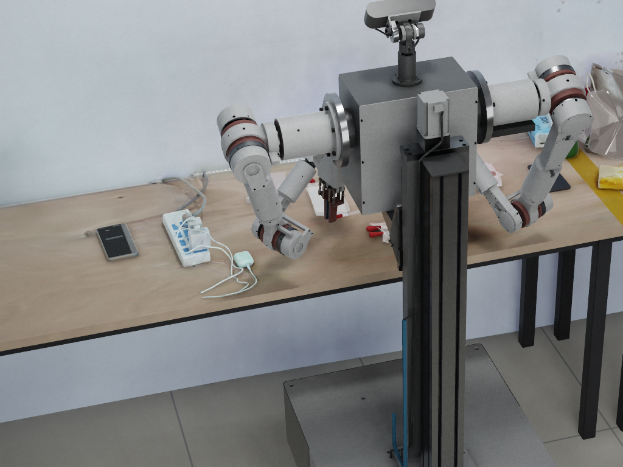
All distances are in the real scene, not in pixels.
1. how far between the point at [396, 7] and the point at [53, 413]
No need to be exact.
about 6 feet
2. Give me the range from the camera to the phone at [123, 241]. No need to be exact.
about 12 feet
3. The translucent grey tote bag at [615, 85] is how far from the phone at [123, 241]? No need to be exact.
about 5 feet
